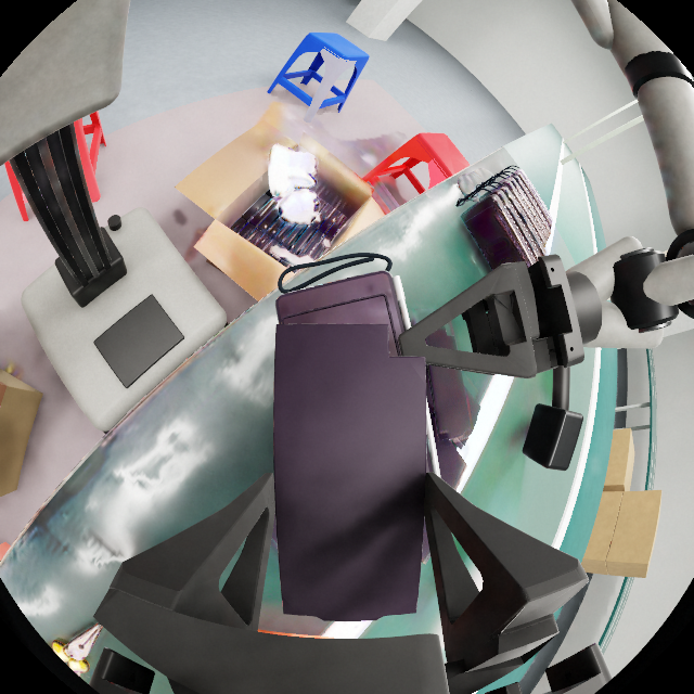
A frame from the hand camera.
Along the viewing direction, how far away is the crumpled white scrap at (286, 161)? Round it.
Depth: 34 inches.
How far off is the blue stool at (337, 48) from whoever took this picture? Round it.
About 37 inches from the camera.
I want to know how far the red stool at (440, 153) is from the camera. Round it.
41 inches from the camera.
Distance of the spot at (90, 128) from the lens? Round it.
25 inches.
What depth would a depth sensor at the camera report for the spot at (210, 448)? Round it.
I'd say 9 inches.
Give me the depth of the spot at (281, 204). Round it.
Around 36 inches.
